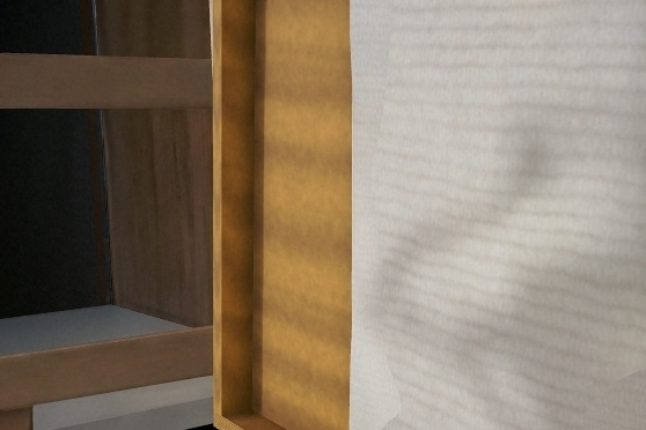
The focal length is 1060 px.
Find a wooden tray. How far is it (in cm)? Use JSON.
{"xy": [226, 245], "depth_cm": 49.2}
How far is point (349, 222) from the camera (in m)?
0.441
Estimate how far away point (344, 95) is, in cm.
43.0
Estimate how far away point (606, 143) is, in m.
0.315
